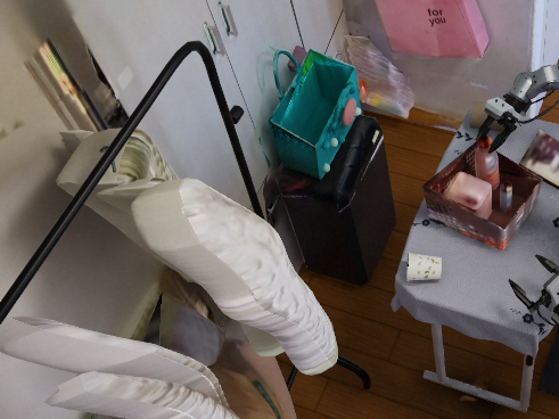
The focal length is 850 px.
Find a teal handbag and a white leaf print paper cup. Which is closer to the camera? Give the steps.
Teal handbag: at (317, 117), depth: about 263.0 cm
White leaf print paper cup: at (425, 272), depth: about 204.5 cm
Comparison: 204.5 < 263.0
Answer: white leaf print paper cup
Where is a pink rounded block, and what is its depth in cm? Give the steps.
Location: (470, 198)
Opposite edges: (465, 207), (480, 179)
Apparent span = sqrt((480 - 465)^2 + (207 - 179)^2) = 32 px
True span: about 8.0 cm
Depth = focal length * true span / apparent span = 850 * 8.0 / 32 = 212.5 cm
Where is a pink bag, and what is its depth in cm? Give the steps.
Location: (422, 1)
Opposite edges: (384, 31), (475, 1)
Apparent span = sqrt((475 - 384)^2 + (31 - 1)^2) = 96 px
True span: about 32.4 cm
Depth = focal length * true span / apparent span = 850 * 32.4 / 96 = 286.9 cm
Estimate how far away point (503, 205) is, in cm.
214.1
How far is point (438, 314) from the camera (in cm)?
208.7
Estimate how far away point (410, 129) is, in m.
3.331
